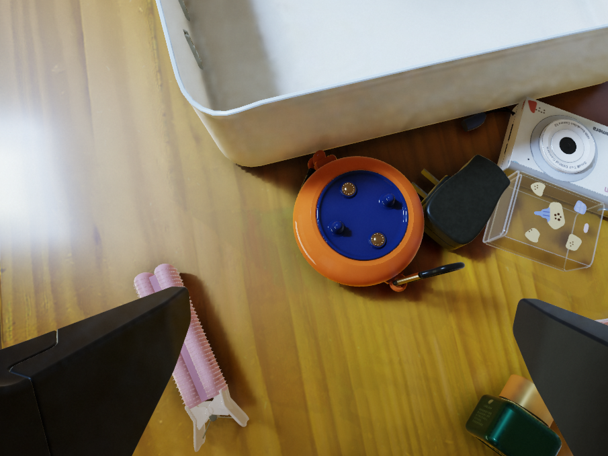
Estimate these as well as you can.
Question: How far should the end effector advance along its axis to be level with the pink hair roller clip at (199, 365)?
(1) 16 cm (2) 10 cm (3) 43 cm (4) 26 cm
Answer: 2

Question: In the wrist camera image, what side-to-side and up-down translation aligns the tool tip with the pink hair roller clip at (199, 365)?
(1) 8 cm to the right, 9 cm down (2) 8 cm to the left, 9 cm down (3) 8 cm to the left, 9 cm up (4) 8 cm to the right, 9 cm up
Answer: 2

Question: The spot at (545, 409) or the orange-rimmed blue disc: which one is nearer the fingertips?
(1) the orange-rimmed blue disc (2) the spot at (545, 409)
Answer: 1

Question: What's the offset between my fingertips and the green square bottle, per axis of my own frame?
(1) 10 cm to the left, 12 cm up, 8 cm forward (2) 10 cm to the right, 12 cm up, 8 cm forward (3) 10 cm to the left, 12 cm down, 8 cm forward (4) 10 cm to the right, 12 cm down, 8 cm forward
Answer: 4

Question: Starting from the current fingertip position, how should the arm move in the gripper frame to reach the spot at (515, 31)?
(1) 14 cm to the left, 10 cm down, 26 cm forward (2) 14 cm to the left, 10 cm up, 26 cm forward (3) 14 cm to the right, 10 cm down, 26 cm forward (4) 14 cm to the right, 10 cm up, 26 cm forward
Answer: 4

Question: fingertips—the spot at (202, 271) distance?
(1) 26 cm (2) 18 cm (3) 12 cm
Answer: 2

Question: I'm aiming for the black power adapter at (448, 208): left or right from here?
(1) right (2) left
Answer: 1

